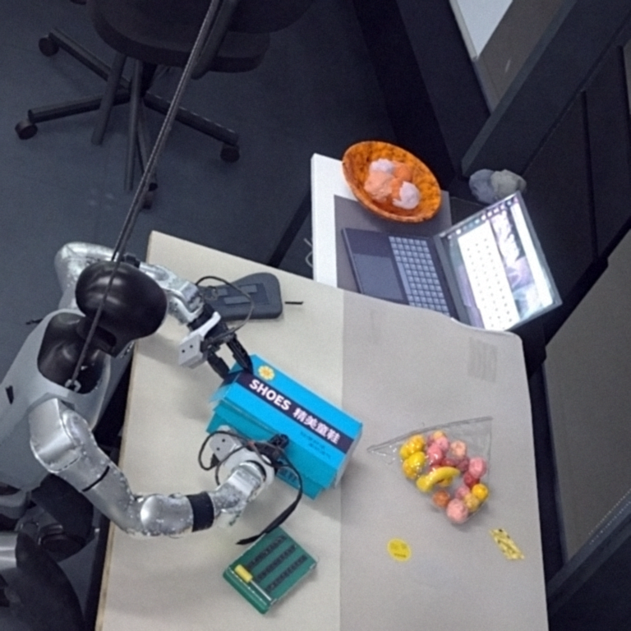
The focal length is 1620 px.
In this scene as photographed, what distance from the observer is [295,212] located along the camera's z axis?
3828 mm

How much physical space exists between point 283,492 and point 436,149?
2049 millimetres

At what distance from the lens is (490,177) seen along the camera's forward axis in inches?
151.60

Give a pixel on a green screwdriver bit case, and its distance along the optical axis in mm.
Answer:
(275,570), 2696 mm

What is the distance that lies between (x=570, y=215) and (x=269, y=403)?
134.7 cm

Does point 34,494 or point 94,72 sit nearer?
point 34,494

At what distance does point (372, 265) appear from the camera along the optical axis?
354.4 centimetres

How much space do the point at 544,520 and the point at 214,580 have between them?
4.507 feet

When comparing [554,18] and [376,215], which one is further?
[554,18]

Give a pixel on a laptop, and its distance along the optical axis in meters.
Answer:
[492,245], 3.582 meters

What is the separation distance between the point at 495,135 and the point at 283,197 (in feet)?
2.022

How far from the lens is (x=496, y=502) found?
303.7 cm

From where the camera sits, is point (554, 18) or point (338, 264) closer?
point (338, 264)

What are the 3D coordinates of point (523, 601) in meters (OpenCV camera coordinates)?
(0.374, 0.513, 2.907)

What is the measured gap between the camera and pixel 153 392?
9.449 feet

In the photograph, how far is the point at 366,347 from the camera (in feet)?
10.391

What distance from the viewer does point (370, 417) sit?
3.049m

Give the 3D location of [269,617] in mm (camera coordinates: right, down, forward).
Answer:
(-77, 498, 2667)

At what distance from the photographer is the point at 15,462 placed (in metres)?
2.574
